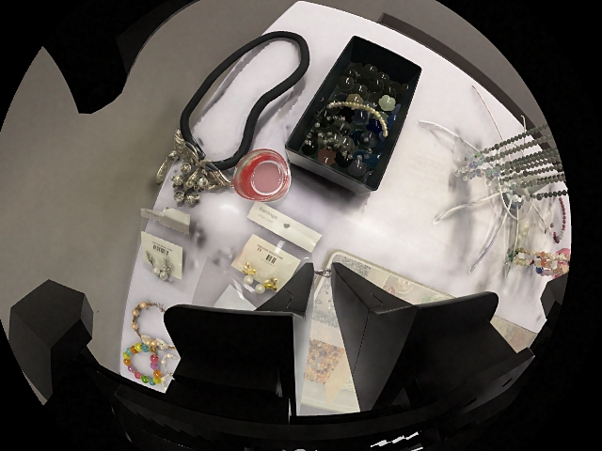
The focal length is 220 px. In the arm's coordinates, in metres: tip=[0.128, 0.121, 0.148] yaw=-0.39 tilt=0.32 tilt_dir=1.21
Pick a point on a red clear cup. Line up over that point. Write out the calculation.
Red clear cup: at (270, 181)
Spot straight below the gripper: (313, 255)
Offset right in the picture: about -0.036 m
Offset up in the picture: about 0.062 m
Picture right, in the arm's axes = (cos(yaw), sin(yaw)) = (cos(-0.39), sin(-0.39)) = (0.925, -0.380)
Picture up, in the arm's axes = (-sin(yaw), cos(yaw)) = (0.380, 0.925)
Move = offset right * picture right + offset up * picture up = -0.036 * (0.925, -0.380) + 0.062 * (0.380, 0.925) = (-0.010, 0.071) m
New position = tip + move = (0.128, 0.121) + (-0.010, 0.071) = (0.118, 0.192) m
Length of the move = sqrt((-0.010)^2 + 0.071^2) = 0.072 m
Lined up to begin with (within 0.02 m)? 0.072 >= 0.02, so no
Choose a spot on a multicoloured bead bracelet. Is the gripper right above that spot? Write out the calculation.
Multicoloured bead bracelet: at (144, 379)
Spot straight below the gripper: (313, 255)
Offset right in the picture: about -0.209 m
Offset up in the picture: about -0.168 m
Picture right, in the arm's axes = (cos(yaw), sin(yaw)) = (cos(-0.39), sin(-0.39)) = (0.925, -0.380)
Picture up, in the arm's axes = (-sin(yaw), cos(yaw)) = (0.380, 0.925)
Move = offset right * picture right + offset up * picture up = -0.209 * (0.925, -0.380) + (-0.168) * (0.380, 0.925) = (-0.257, -0.076) m
New position = tip + move = (0.128, 0.121) + (-0.257, -0.076) = (-0.129, 0.045) m
Length of the move = sqrt((-0.257)^2 + (-0.076)^2) = 0.268 m
Lined up (within 0.02 m)? 0.268 >= 0.02, so no
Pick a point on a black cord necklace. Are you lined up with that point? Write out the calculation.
Black cord necklace: at (213, 177)
Spot straight below the gripper: (313, 255)
Offset right in the picture: about -0.084 m
Offset up in the picture: about 0.066 m
Picture right, in the arm's axes = (cos(yaw), sin(yaw)) = (cos(-0.39), sin(-0.39)) = (0.925, -0.380)
Picture up, in the arm's axes = (-sin(yaw), cos(yaw)) = (0.380, 0.925)
Move = offset right * picture right + offset up * picture up = -0.084 * (0.925, -0.380) + 0.066 * (0.380, 0.925) = (-0.053, 0.093) m
New position = tip + move = (0.128, 0.121) + (-0.053, 0.093) = (0.075, 0.214) m
Length of the move = sqrt((-0.053)^2 + 0.093^2) = 0.107 m
Lined up (within 0.02 m)? 0.107 >= 0.02, so no
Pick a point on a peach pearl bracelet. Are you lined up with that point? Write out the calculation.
Peach pearl bracelet: at (161, 348)
Spot straight below the gripper: (313, 255)
Offset right in the picture: about -0.164 m
Offset up in the picture: about -0.109 m
Picture right, in the arm's axes = (cos(yaw), sin(yaw)) = (cos(-0.39), sin(-0.39)) = (0.925, -0.380)
Picture up, in the arm's axes = (-sin(yaw), cos(yaw)) = (0.380, 0.925)
Move = offset right * picture right + offset up * picture up = -0.164 * (0.925, -0.380) + (-0.109) * (0.380, 0.925) = (-0.193, -0.039) m
New position = tip + move = (0.128, 0.121) + (-0.193, -0.039) = (-0.065, 0.082) m
Length of the move = sqrt((-0.193)^2 + (-0.039)^2) = 0.197 m
Lined up (within 0.02 m)? 0.197 >= 0.02, so no
